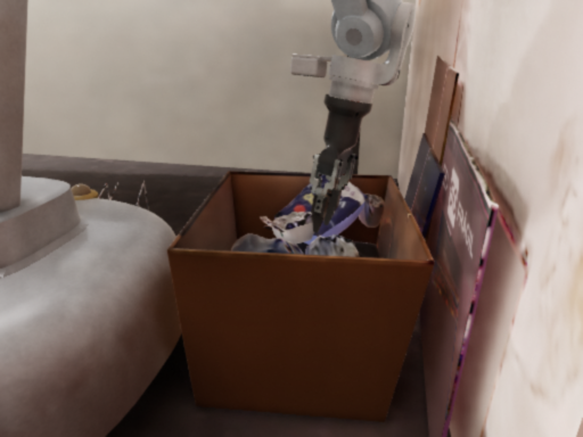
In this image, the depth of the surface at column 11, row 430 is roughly 0.5 metres.
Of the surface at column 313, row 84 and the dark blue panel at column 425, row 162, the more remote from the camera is the surface at column 313, row 84.
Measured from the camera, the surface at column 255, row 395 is 0.7 metres away.
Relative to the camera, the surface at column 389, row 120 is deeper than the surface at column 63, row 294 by 1.2 metres.
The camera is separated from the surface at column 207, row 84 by 1.9 metres.
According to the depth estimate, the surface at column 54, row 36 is 2.0 metres from the camera.
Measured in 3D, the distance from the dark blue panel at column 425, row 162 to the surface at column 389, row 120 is 0.9 metres.
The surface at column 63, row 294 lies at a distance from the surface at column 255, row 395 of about 0.3 metres.
